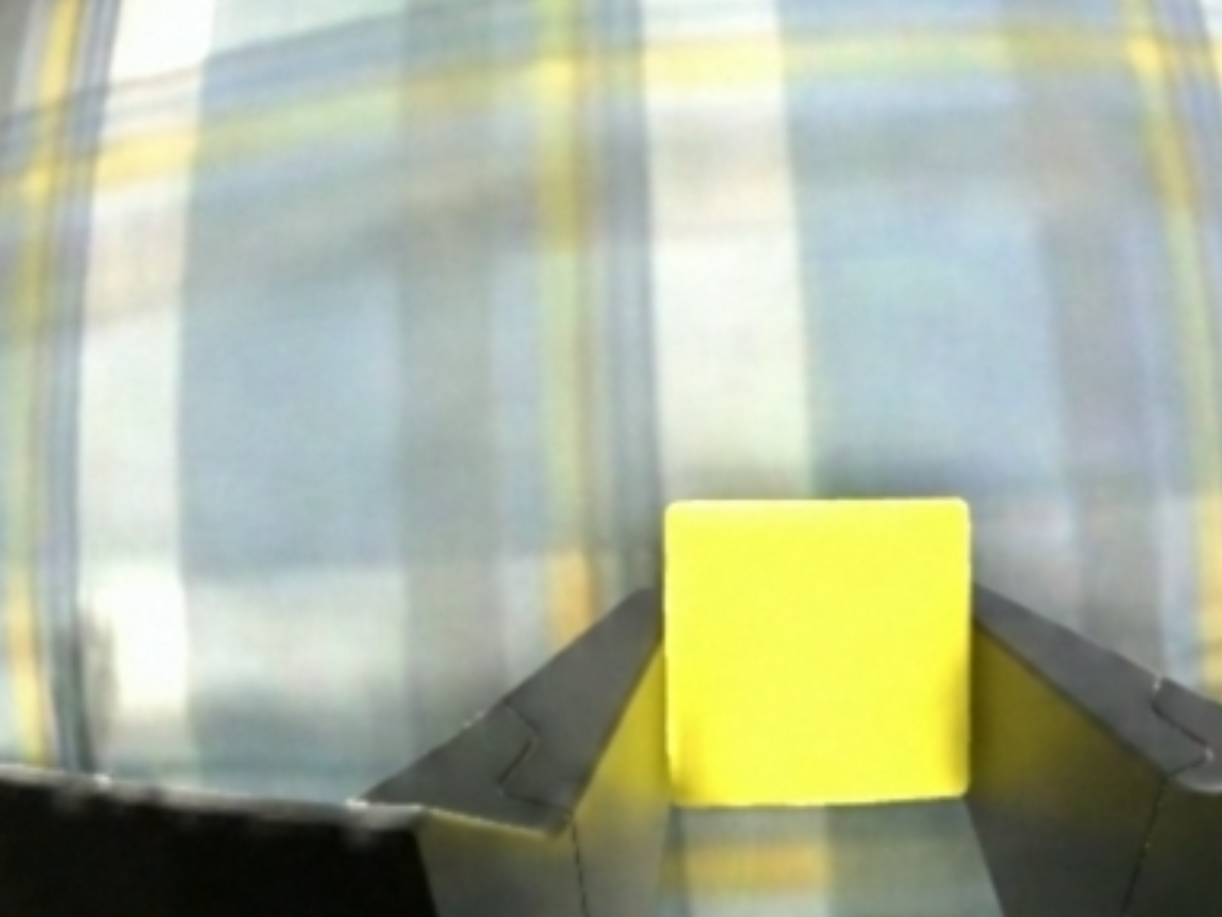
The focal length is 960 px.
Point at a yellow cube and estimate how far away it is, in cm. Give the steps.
Pixel: (873, 644)
Edge pixels: (668, 655), (970, 650)
Size in pixels = √((970 - 668)² + (655 - 650)²) = 302 px
Real size ≈ 3.0 cm
Distance = focal length · real size / size in pixels = 960 · 3.0 / 302 = 9.5 cm
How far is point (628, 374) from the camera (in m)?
0.124
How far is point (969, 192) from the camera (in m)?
0.127
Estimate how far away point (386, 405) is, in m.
0.123
